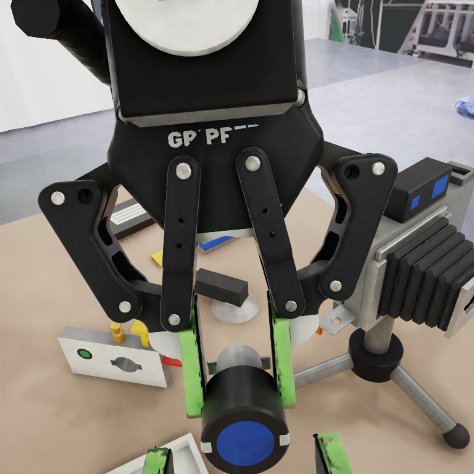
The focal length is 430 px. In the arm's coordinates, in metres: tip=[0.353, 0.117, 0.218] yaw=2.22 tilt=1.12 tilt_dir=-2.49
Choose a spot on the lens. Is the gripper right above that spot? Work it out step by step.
Lens: at (231, 423)
Going straight down, the gripper lands: below the image
Error right in the image ≈ -0.003 m
Error up in the image ≈ 0.014 m
Image right, in the arm's axes = (cos(yaw), sin(yaw)) = (cos(2.22), sin(2.22)) = (-0.605, 0.797)
Image up, in the arm's axes = (-sin(yaw), cos(yaw)) = (-0.797, -0.605)
Move = error right × image right + error up × image up = -0.003 × (-0.605, 0.797) + 0.014 × (-0.797, -0.605) = (-0.009, -0.011) m
Goal = tip + move = (0.353, 0.117) + (-0.009, -0.011) = (0.344, 0.106) m
Distance to move = √((-0.009)² + (-0.011)²) = 0.014 m
Lined up (within 0.02 m)? 0.014 < 0.02, so yes
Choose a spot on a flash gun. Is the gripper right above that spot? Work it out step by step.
Flash gun: at (230, 293)
Going straight down, the gripper lands: below the image
Error right in the image ≈ -0.002 m
Error up in the image ≈ 0.284 m
Image right, in the arm's axes = (cos(yaw), sin(yaw)) = (cos(2.22), sin(2.22)) = (-0.605, 0.797)
Image up, in the arm's axes = (-sin(yaw), cos(yaw)) = (-0.797, -0.605)
Move = error right × image right + error up × image up = -0.002 × (-0.605, 0.797) + 0.284 × (-0.797, -0.605) = (-0.225, -0.173) m
Goal = tip + move = (0.353, 0.117) + (-0.225, -0.173) = (0.128, -0.056) m
Distance to move = √((-0.225)² + (-0.173)²) = 0.284 m
Lined up (within 0.02 m)? 0.284 ≥ 0.02, so no
